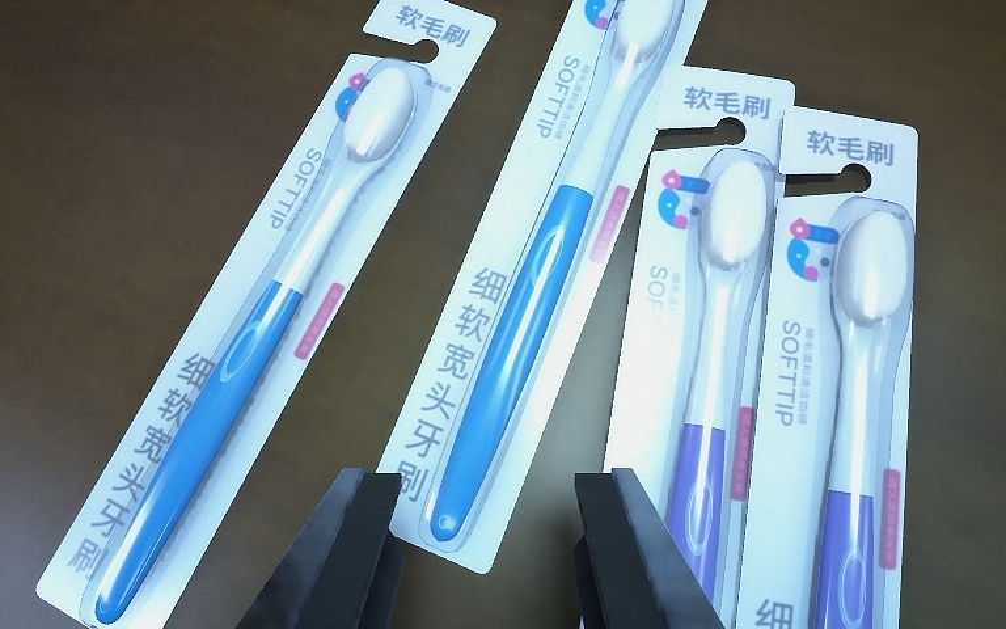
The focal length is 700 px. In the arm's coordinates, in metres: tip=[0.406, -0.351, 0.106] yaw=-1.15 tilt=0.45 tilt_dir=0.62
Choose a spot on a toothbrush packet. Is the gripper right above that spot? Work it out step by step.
Toothbrush packet: at (582, 122)
Where the gripper would land: (511, 506)
Gap right in the picture ≈ 0.023 m
Gap up in the picture ≈ 0.111 m
Picture right, in the arm's axes = (cos(yaw), sin(yaw)) = (cos(-1.15), sin(-1.15)) = (0.408, -0.913)
Picture up, in the arm's axes = (-sin(yaw), cos(yaw)) = (0.913, 0.408)
Move = gap right × picture right + gap up × picture up = 0.023 × (0.408, -0.913) + 0.111 × (0.913, 0.408) = (0.111, 0.024) m
New position = tip + move = (0.406, -0.351) + (0.111, 0.024) = (0.517, -0.327) m
Length of the move = √(0.111² + 0.024²) = 0.114 m
Lined up (within 0.02 m)? 0.114 ≥ 0.02, so no
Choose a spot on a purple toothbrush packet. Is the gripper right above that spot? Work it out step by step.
Purple toothbrush packet: at (849, 484)
Where the gripper would land: (511, 506)
Gap right in the picture ≈ 0.088 m
Gap up in the picture ≈ 0.006 m
Picture right, in the arm's axes = (cos(yaw), sin(yaw)) = (cos(-1.15), sin(-1.15)) = (0.408, -0.913)
Picture up, in the arm's axes = (-sin(yaw), cos(yaw)) = (0.913, 0.408)
Move = gap right × picture right + gap up × picture up = 0.088 × (0.408, -0.913) + 0.006 × (0.913, 0.408) = (0.041, -0.078) m
New position = tip + move = (0.406, -0.351) + (0.041, -0.078) = (0.447, -0.429) m
Length of the move = √(0.041² + (-0.078)²) = 0.088 m
Lined up (within 0.02 m)? 0.088 ≥ 0.02, so no
